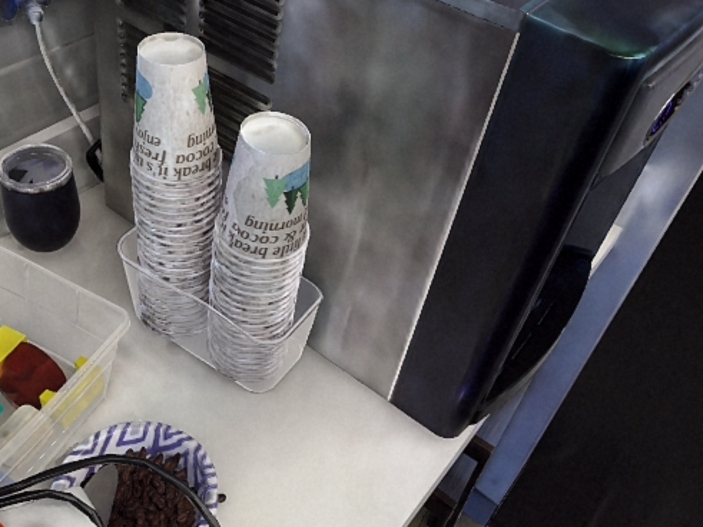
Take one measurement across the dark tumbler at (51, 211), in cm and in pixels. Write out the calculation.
Physical span ≈ 8.6 cm
Endpoints: (4, 218), (80, 208)
Span in the image = √((80 − 4)² + (218 − 208)²) = 77 px
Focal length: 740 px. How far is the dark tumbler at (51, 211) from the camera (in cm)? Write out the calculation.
Depth = focal length × physical span ÷ span in the image = 740 × 8.6 ÷ 77 = 82.6 cm
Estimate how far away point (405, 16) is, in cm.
56.1
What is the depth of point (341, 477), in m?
0.737
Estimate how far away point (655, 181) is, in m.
1.001
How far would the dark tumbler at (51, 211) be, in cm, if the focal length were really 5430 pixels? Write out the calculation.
Depth = focal length × physical span ÷ span in the image = 5430 × 8.6 ÷ 77 = 606.5 cm
